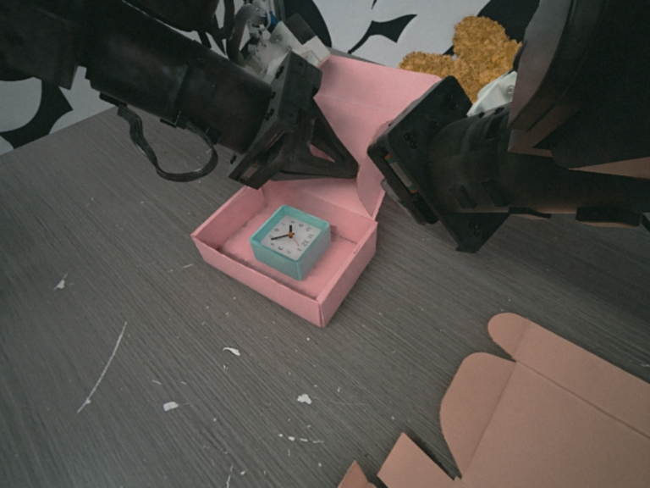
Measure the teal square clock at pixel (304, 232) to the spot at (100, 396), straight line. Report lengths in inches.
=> 8.7
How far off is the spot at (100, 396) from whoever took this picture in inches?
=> 11.0
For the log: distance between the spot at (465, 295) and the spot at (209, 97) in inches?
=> 10.7
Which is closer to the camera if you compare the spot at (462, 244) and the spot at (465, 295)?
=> spot at (462, 244)
